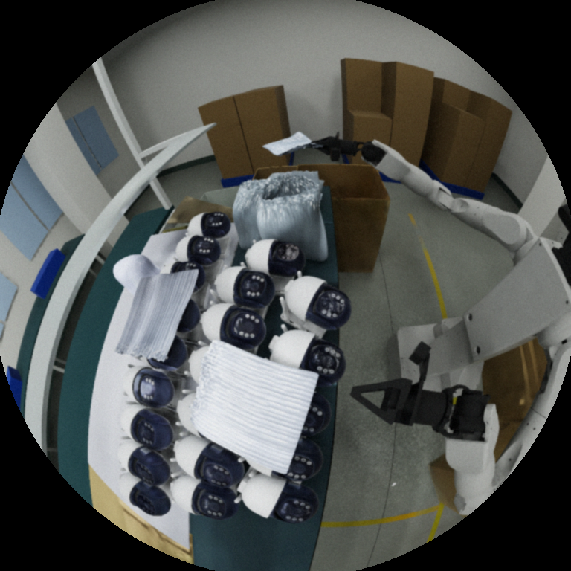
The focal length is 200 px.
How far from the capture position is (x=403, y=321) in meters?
1.335

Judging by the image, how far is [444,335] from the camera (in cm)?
70.5

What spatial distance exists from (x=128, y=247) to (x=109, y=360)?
0.739 metres

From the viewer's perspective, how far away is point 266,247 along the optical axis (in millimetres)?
550

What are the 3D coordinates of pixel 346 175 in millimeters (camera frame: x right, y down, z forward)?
(459, -827, 1315)

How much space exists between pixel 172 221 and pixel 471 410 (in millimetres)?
1440

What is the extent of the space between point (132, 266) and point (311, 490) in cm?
83.8

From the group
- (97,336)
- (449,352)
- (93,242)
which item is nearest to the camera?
(93,242)

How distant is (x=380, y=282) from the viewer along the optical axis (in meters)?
1.535

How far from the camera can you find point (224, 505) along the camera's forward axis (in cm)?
23.6

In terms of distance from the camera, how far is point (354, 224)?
118.0 cm

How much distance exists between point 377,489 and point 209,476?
127.9 centimetres

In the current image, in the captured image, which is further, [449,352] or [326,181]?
[326,181]

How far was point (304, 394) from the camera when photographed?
0.337 meters

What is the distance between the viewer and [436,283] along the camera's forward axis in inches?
56.68

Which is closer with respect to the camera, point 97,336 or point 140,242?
point 97,336

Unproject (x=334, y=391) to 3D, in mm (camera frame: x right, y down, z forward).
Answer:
(138, 296, 501)
